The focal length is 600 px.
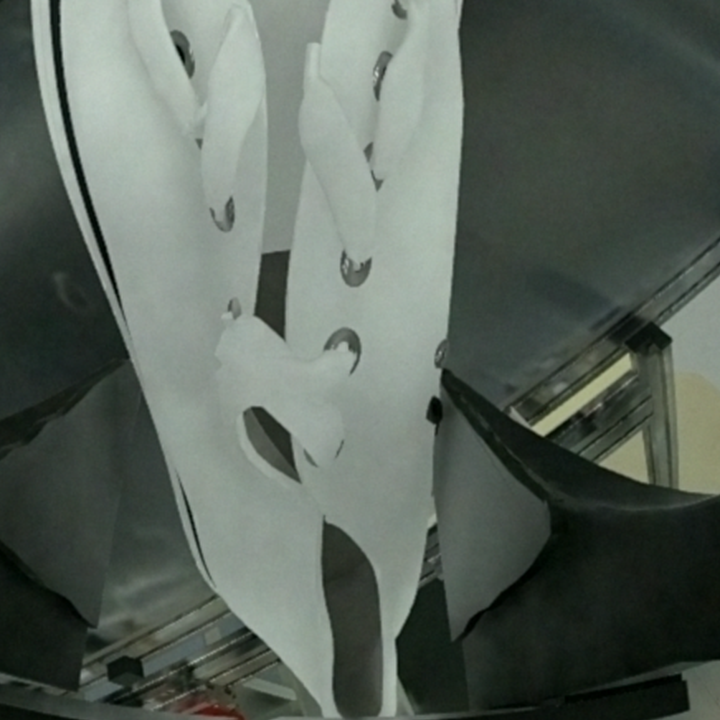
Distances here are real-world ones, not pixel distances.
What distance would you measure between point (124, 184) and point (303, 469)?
0.06 m

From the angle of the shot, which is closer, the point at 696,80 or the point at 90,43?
the point at 90,43

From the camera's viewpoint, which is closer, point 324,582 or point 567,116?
point 324,582

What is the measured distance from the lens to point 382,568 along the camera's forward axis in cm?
13.2

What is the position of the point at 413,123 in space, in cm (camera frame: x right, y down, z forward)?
(0.9, -4.0, 9.5)

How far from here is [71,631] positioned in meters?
0.10

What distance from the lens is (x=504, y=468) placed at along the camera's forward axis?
0.295ft

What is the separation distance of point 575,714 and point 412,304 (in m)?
0.08

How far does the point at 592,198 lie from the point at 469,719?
0.37 meters

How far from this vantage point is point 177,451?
130 millimetres

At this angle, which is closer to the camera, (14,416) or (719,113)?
(14,416)

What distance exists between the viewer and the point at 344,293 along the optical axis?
0.10 meters

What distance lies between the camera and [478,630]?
10.9 centimetres

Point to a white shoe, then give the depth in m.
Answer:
(289, 194), 0.123 m

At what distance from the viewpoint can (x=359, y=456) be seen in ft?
0.38

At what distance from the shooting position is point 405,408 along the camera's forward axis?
0.391 feet

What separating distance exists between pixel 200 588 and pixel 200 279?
0.42 metres

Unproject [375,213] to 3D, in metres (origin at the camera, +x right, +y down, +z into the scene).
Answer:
(0.003, -0.024, 0.096)
